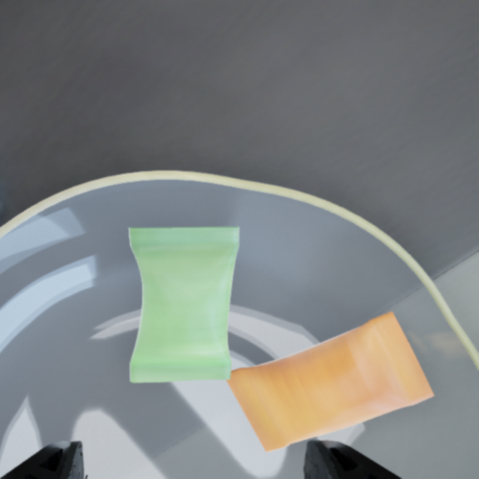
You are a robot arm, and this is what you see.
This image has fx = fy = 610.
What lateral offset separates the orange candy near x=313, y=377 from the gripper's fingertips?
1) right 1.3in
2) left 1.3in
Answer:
1)
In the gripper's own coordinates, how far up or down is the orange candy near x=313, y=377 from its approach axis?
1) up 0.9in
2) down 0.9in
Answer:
2)
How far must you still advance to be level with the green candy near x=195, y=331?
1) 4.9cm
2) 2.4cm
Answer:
1)
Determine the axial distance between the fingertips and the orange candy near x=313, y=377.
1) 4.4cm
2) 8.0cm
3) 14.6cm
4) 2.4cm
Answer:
1)
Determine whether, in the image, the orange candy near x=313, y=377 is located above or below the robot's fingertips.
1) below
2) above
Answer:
2)
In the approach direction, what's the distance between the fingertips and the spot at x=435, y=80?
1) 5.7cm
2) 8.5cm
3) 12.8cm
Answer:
2)
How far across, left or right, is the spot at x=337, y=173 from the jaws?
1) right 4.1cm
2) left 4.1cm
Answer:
1)
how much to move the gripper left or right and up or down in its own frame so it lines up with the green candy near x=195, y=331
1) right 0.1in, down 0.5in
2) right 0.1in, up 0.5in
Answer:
1)
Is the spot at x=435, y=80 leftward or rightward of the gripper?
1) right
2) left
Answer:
1)
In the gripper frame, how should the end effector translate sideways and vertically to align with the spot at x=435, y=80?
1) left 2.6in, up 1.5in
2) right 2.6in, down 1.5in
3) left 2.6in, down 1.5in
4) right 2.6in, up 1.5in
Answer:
4)
